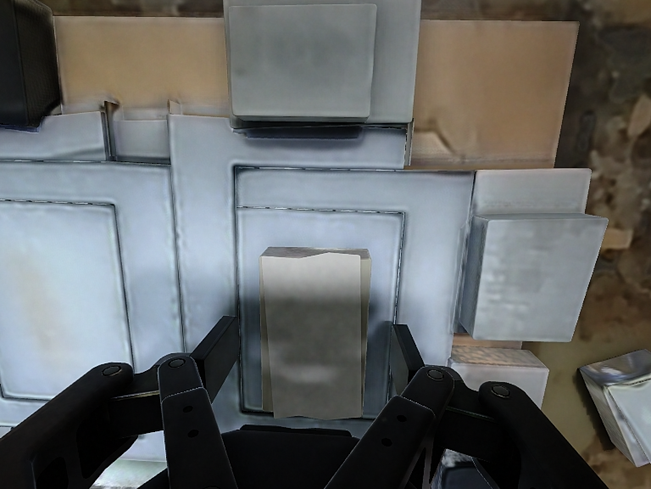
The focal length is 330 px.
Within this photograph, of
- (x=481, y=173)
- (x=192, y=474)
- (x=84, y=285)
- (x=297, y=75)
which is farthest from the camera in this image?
(x=84, y=285)

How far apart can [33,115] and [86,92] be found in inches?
0.99

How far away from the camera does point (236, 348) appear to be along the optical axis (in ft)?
0.502

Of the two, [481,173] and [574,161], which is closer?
[481,173]

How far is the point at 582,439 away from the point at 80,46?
36.5cm

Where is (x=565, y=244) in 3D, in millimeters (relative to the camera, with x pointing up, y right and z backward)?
(0, 99, -135)

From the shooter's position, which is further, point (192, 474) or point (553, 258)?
point (553, 258)

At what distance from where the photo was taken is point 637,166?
0.173 meters

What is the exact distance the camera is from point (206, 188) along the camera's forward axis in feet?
0.513

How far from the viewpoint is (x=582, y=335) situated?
0.644 feet

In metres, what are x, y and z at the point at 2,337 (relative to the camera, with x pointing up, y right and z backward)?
(-0.051, -0.178, -0.181)

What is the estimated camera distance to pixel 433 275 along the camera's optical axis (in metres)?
0.161

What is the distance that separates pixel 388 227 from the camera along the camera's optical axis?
0.157 m

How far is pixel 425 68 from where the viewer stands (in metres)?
0.153

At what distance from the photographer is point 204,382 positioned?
0.391 ft

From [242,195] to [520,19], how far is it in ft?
0.528

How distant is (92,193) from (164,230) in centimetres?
3.8
